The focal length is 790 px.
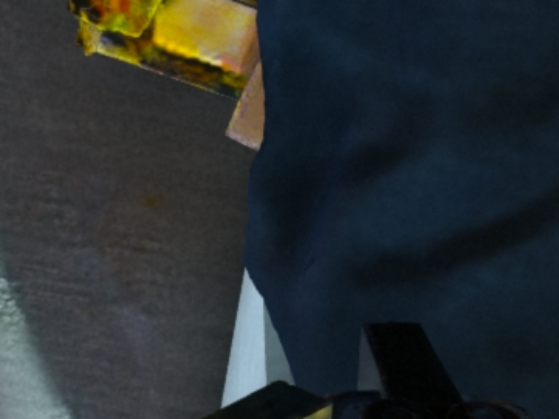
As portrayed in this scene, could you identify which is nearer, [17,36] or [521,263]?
[521,263]

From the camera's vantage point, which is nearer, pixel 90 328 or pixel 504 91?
pixel 504 91

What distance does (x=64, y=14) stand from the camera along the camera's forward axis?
2.867 feet

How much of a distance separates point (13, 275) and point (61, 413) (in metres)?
0.20

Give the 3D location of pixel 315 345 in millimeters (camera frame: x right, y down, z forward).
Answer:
(8, 32, 188)

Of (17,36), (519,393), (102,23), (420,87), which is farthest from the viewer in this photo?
(17,36)

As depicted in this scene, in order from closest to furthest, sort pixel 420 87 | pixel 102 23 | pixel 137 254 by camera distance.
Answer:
pixel 420 87 < pixel 102 23 < pixel 137 254

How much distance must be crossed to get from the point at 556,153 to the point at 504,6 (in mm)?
34

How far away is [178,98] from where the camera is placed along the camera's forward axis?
0.91 metres

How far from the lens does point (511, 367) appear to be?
0.622 ft

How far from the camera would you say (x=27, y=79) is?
35.14 inches

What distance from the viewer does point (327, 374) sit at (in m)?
0.19

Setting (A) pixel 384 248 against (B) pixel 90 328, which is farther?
(B) pixel 90 328

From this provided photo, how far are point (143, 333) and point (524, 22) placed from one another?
87.1cm

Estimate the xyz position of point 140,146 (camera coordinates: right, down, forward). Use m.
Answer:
(-0.164, -0.075, 0.920)

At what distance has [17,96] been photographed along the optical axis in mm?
898

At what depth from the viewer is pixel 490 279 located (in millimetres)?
183

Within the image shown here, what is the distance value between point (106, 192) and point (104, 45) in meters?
0.40

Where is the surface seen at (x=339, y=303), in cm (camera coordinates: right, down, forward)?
(1.4, 2.2, 18.4)

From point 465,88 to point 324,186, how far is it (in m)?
0.04

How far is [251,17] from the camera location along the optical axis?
0.56m

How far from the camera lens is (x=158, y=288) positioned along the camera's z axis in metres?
0.97
